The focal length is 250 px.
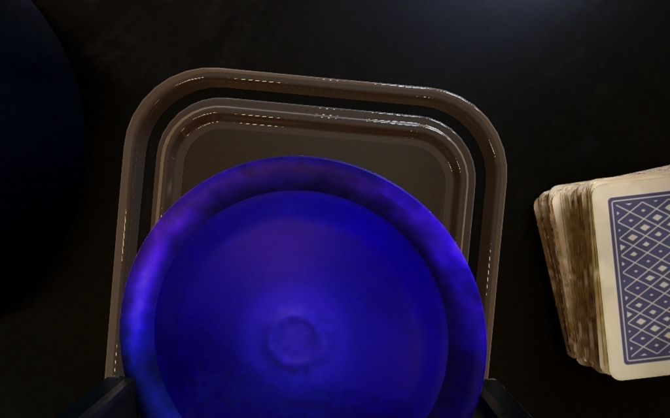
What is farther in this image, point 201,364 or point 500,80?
point 500,80

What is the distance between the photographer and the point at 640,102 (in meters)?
0.095

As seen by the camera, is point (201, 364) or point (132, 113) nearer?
point (201, 364)

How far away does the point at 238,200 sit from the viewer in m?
0.061

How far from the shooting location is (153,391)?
6.3 cm

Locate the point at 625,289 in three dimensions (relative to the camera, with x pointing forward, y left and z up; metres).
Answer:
(0.079, -0.091, -0.025)

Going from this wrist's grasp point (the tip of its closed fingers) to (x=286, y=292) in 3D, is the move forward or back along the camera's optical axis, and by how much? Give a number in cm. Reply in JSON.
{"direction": "back", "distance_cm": 1.7}

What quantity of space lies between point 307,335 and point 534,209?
3.64 inches

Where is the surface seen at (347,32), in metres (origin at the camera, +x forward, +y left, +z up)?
(0.095, -0.005, 0.066)

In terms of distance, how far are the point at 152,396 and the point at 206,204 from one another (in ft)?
0.164

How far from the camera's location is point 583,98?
9.5 centimetres

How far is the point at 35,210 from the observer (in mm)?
82

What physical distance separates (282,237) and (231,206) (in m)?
0.015

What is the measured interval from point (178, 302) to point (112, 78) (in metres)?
0.091

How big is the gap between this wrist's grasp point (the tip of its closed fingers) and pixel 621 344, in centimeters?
9.9

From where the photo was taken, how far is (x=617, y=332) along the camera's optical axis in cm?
7.9

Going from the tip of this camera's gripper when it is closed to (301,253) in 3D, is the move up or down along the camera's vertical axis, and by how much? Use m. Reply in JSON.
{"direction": "up", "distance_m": 0.042}

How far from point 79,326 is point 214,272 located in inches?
3.20

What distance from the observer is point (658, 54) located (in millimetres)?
95

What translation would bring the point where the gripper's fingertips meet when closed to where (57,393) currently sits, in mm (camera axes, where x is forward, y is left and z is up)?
(19, 97, -17)

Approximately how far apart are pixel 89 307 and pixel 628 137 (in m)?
0.213

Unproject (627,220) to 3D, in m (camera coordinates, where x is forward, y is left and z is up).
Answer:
(0.079, -0.091, -0.004)

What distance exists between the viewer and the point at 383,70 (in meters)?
0.095

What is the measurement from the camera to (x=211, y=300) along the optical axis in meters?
0.062
